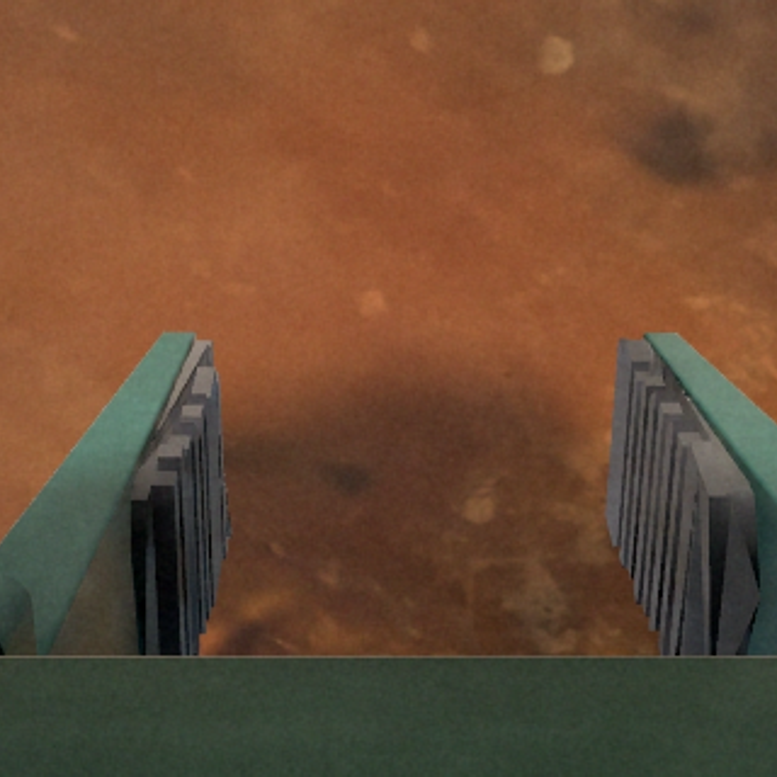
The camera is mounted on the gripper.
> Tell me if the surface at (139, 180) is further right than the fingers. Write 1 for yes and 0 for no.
0
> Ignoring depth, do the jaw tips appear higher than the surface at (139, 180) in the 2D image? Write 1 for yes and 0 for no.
0
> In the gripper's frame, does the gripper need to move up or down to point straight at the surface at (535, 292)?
down
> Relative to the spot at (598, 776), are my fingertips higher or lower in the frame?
higher
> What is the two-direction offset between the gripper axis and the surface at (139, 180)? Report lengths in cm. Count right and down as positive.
[-8.4, 1.5]
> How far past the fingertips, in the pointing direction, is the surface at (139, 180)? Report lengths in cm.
28.6
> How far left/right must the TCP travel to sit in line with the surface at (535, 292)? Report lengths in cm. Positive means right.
5.5
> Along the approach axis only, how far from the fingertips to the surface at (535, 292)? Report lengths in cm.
28.5
